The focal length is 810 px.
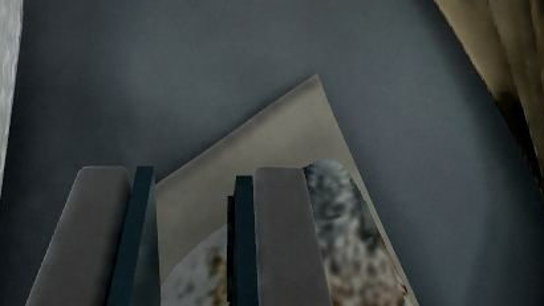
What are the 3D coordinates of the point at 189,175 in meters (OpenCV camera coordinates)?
(-0.023, 0.006, 0.228)

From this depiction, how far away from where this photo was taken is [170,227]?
21.9 centimetres

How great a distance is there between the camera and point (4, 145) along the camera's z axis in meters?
0.219

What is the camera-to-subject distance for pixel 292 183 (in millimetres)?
93

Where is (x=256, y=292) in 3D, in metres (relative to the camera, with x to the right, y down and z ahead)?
(-0.001, 0.013, 0.076)

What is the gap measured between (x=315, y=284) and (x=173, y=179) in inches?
6.05

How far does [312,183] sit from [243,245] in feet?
0.459

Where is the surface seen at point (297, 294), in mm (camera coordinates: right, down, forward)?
(2, 13, 74)

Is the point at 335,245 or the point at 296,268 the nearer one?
the point at 296,268

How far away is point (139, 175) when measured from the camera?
3.68 inches

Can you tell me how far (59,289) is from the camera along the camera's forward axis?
74mm

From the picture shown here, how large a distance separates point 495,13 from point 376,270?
0.098 meters

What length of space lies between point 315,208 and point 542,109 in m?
0.074

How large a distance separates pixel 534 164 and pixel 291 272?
6.51 inches

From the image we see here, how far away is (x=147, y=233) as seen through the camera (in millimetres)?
88

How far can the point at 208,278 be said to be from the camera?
20.4cm

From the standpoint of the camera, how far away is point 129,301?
7.2 centimetres

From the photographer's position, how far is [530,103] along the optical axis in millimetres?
236

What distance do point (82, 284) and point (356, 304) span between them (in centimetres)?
12.9

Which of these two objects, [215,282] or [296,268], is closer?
[296,268]
